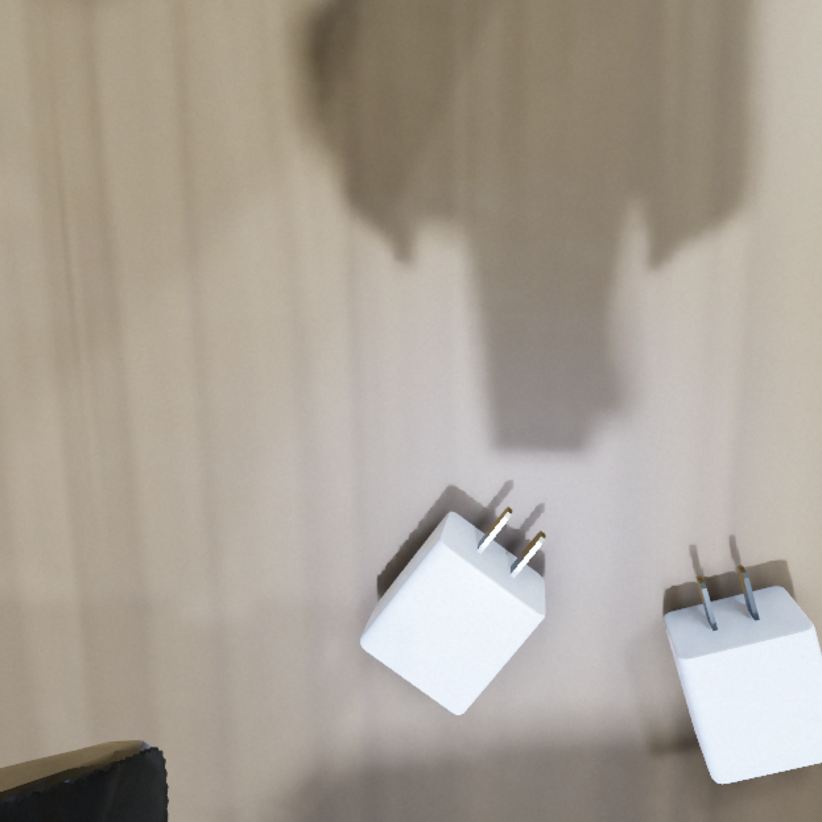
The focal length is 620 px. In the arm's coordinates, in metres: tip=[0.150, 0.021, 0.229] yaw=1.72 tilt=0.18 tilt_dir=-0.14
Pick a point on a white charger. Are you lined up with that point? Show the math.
White charger: at (773, 697)
Going straight down, the gripper lands at: (527, 434)
Error right in the image ~ 0.072 m
Error up in the image ~ -0.071 m
Image right, in the arm's axes = (cos(yaw), sin(yaw)) = (cos(1.72), sin(1.72)) = (-0.149, 0.989)
Image up, in the arm's axes = (-sin(yaw), cos(yaw)) = (-0.989, -0.149)
Move = error right * image right + error up * image up = 0.072 * (-0.149, 0.989) + (-0.071) * (-0.989, -0.149) = (0.059, 0.082) m
Target = tip + move = (0.150, 0.021) + (0.059, 0.082) = (0.209, 0.103) m
Distance to move = sqrt(0.059**2 + 0.082**2) = 0.101 m
Lined up (within 0.02 m)? 0.101 >= 0.02, so no
